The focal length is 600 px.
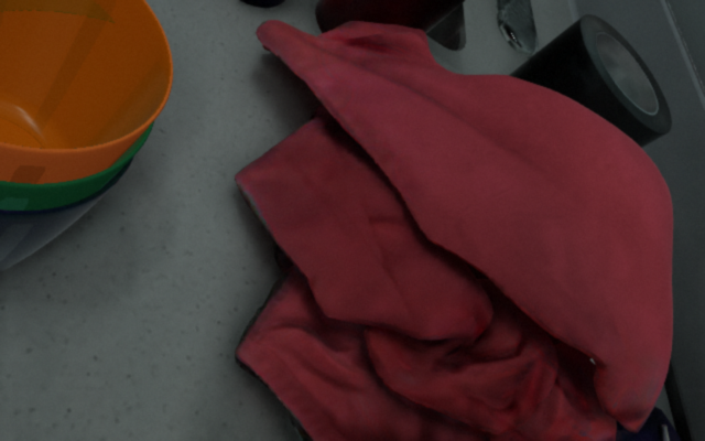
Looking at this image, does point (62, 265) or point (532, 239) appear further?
point (532, 239)

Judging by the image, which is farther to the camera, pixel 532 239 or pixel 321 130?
pixel 321 130

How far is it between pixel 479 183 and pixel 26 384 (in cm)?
20.9

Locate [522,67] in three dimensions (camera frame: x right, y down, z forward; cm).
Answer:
(14.3, -12.8, 50.4)

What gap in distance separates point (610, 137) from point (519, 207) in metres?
0.084

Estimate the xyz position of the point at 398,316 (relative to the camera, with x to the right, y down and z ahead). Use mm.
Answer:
(21, 44, 271)

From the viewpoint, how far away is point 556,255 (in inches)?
11.23

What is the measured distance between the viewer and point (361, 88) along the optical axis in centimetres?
30.5

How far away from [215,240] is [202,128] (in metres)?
0.066

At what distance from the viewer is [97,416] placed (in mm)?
226

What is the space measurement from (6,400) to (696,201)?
0.551 meters

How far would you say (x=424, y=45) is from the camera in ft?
1.166

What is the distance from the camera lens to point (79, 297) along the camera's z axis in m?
0.242

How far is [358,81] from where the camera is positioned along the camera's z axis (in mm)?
308

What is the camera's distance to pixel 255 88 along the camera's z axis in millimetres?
358

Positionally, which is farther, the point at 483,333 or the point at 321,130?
the point at 321,130

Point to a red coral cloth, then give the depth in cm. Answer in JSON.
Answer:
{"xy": [498, 232], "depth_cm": 27.7}

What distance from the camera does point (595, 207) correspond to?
1.020 feet
